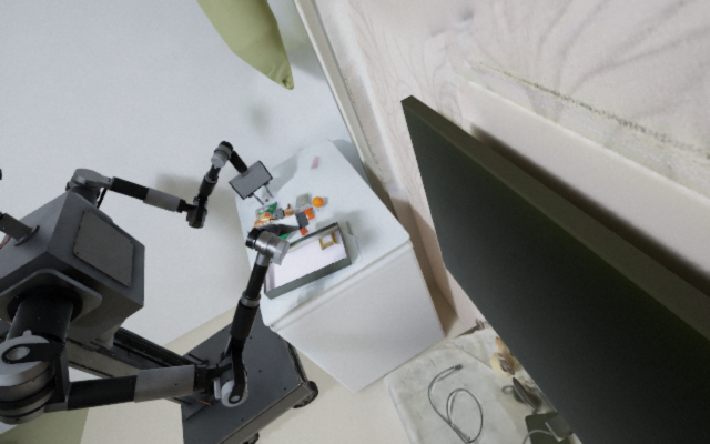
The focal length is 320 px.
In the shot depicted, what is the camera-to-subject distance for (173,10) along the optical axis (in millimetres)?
1180

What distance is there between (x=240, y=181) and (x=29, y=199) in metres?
0.964

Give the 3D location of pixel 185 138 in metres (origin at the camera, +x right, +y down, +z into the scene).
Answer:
(-0.768, -0.380, 1.464)

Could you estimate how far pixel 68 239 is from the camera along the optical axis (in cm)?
81.7

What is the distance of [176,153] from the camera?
1.492 meters

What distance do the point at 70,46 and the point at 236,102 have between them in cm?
57.4

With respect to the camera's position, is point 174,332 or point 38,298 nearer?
point 38,298

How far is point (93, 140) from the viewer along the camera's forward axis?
4.415ft

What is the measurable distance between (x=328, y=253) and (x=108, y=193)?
1.153m

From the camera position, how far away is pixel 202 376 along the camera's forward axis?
0.766 meters

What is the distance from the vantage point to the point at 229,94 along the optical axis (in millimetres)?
1415

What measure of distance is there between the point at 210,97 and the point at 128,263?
0.789 m

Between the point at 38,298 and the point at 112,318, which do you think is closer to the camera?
the point at 38,298

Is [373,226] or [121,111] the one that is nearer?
[373,226]

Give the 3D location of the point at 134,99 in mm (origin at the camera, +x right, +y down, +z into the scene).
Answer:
(-892, -497, 1307)

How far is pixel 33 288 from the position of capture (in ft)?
2.356

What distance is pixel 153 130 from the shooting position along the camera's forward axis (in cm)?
140.0
